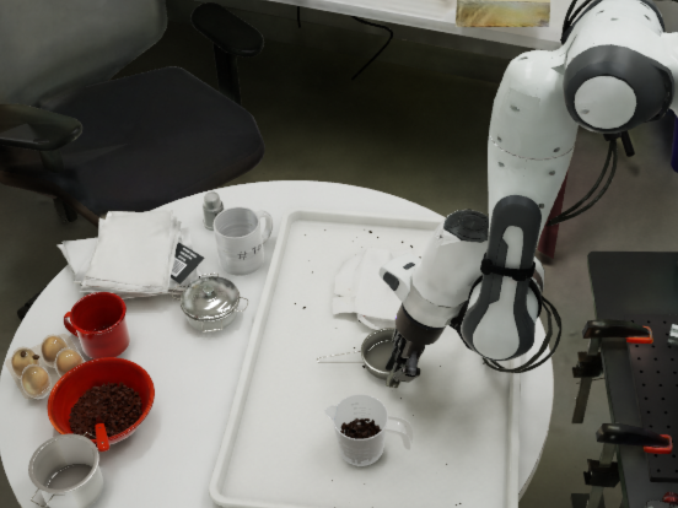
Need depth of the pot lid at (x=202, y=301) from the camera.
182 cm from the camera.
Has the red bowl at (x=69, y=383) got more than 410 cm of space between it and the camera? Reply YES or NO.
NO
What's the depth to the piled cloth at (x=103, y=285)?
Roughly 184 cm from the viewpoint.
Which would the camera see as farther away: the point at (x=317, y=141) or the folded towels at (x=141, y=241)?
The point at (x=317, y=141) is further.
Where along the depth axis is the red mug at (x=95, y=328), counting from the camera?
Its depth is about 185 cm.
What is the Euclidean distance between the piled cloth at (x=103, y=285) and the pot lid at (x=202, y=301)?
Just about 17 cm.
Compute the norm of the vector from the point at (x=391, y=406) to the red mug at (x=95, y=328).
The distance is about 53 cm.
